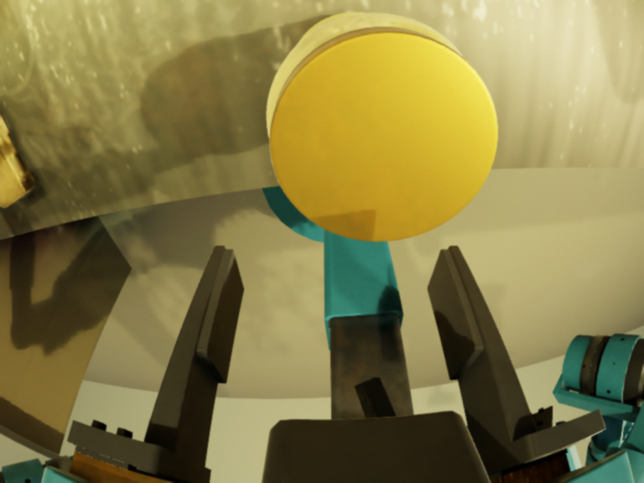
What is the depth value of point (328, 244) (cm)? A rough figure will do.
About 68 cm.
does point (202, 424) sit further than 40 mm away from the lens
Yes.
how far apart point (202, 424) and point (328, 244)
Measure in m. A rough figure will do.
About 0.61 m.
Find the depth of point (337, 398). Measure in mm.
About 435 mm.
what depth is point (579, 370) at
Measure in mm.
About 262 mm.
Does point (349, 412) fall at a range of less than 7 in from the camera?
No.
